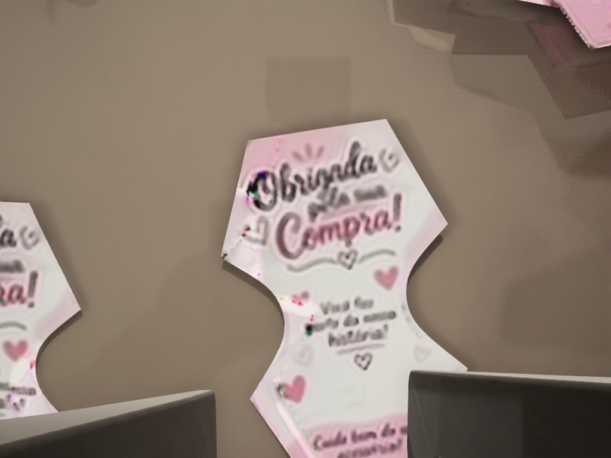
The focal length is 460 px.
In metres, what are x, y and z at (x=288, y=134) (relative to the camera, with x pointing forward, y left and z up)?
(0.101, 0.004, 0.021)

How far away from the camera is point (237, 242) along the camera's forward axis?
105 millimetres

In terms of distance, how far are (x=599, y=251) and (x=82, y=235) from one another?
11.9 centimetres

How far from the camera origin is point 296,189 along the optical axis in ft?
0.337

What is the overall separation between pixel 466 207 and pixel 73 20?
0.098m

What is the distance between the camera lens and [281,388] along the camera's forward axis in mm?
108

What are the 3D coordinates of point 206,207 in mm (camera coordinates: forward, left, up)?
(106, 23, 5)

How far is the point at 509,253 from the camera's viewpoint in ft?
0.351

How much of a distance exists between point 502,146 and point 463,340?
46 millimetres

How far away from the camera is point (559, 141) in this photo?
0.344 feet

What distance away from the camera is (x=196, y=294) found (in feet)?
0.353

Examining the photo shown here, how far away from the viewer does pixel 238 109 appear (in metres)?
0.104

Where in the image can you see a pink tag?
(317, 212)

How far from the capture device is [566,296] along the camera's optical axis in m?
0.108
